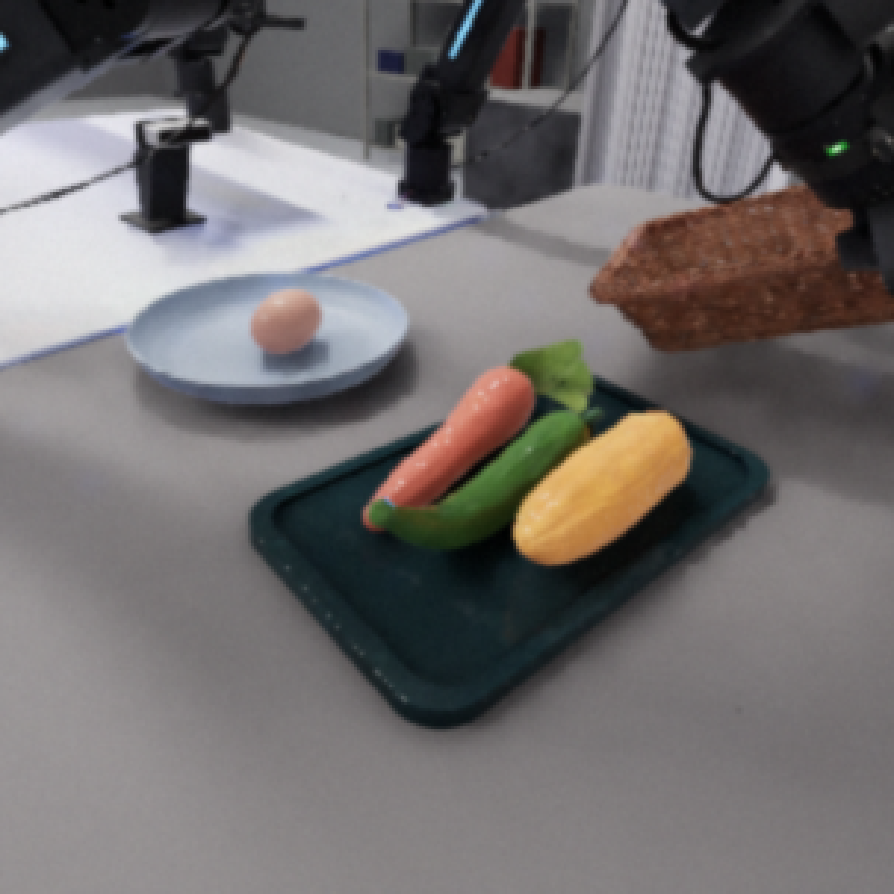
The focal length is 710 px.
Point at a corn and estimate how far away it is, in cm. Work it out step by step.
Pixel: (606, 470)
Endpoints: (572, 455), (631, 525)
Apparent span = √((631 - 572)² + (525 - 455)²) = 92 px
True span ≈ 4.3 cm
Distance from the camera = focal length × true span / apparent span = 710 × 4.3 / 92 = 33.2 cm
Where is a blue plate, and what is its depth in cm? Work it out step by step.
Pixel: (175, 343)
Endpoints: (123, 337), (404, 337)
Apparent span = 404 - 123 = 281 px
True span ≈ 19.4 cm
Distance from the camera = focal length × true span / apparent span = 710 × 19.4 / 281 = 49.0 cm
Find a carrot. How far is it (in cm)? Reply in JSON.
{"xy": [497, 417], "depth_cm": 40.3}
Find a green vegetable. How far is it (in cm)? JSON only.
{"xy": [455, 511], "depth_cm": 33.0}
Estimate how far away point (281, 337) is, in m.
0.497
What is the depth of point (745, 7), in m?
0.309
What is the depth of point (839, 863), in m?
0.233
